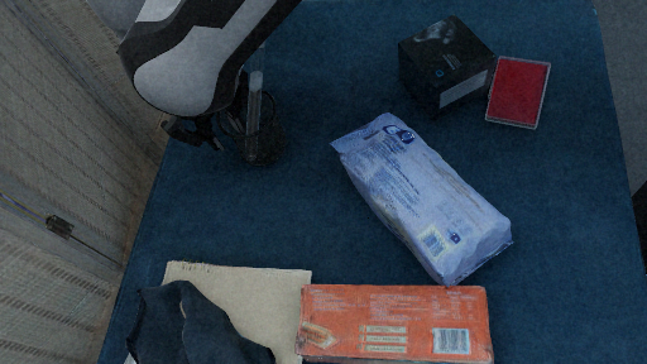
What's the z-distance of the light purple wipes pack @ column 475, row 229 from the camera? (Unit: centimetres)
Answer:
54.8
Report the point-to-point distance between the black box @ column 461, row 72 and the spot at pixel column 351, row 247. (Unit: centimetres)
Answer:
29.6
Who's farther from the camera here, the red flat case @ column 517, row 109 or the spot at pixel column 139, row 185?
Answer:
spot at pixel column 139, row 185
